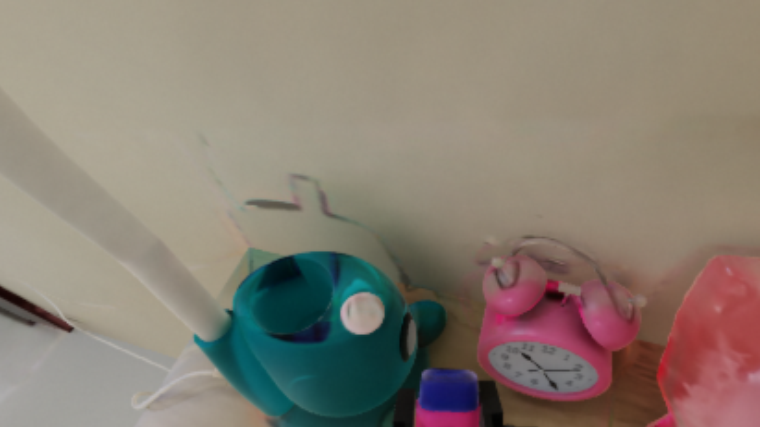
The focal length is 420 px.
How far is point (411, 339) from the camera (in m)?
0.280
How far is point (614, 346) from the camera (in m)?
0.238
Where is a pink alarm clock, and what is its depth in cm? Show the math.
Position in the image: (572, 346)
Edges: (482, 288), (611, 352)
Size in the image = sqrt((611 - 482)**2 + (352 - 288)**2) = 144 px
Actual size ~ 8.7 cm
Depth = focal length * actual size / size in the image = 420 * 8.7 / 144 = 25.4 cm
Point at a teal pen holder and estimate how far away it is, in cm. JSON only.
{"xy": [318, 337], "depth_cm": 23.3}
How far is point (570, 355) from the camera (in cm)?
25.5
